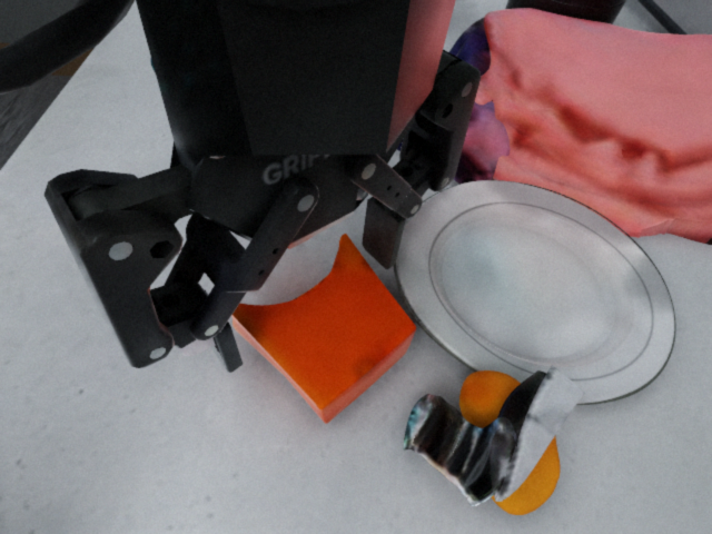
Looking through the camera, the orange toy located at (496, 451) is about 15.5 centimeters away.
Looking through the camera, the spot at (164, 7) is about 7.7 centimeters away.
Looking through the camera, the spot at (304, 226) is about 14.5 centimeters away.
